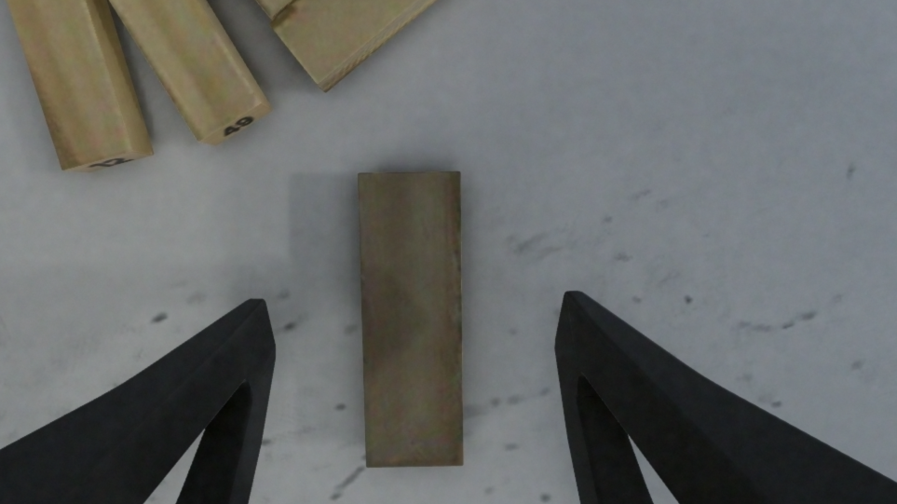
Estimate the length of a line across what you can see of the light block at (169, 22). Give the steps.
True size ≈ 1.8 cm
Edge pixels: (136, 43), (206, 0)
Size in pixels = √((206 − 136)² + (43 − 0)²) = 82 px
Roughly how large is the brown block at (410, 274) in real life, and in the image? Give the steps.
True size ≈ 6.7 cm
Edge pixels: (409, 171), (413, 466)
Size in pixels = √((413 − 409)² + (466 − 171)²) = 295 px
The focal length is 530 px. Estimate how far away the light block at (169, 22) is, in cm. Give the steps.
Depth = focal length × true size / size in pixels = 530 × 1.8 / 82 = 11.6 cm
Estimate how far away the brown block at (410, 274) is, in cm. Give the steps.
Depth = focal length × true size / size in pixels = 530 × 6.7 / 295 = 12.0 cm
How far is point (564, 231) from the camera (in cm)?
12.8
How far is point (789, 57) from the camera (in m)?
0.124
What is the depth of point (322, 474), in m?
0.134
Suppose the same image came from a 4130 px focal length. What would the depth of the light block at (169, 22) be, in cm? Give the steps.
Depth = focal length × true size / size in pixels = 4130 × 1.8 / 82 = 90.7 cm
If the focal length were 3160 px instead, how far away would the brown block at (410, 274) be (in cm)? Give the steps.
Depth = focal length × true size / size in pixels = 3160 × 6.7 / 295 = 71.8 cm
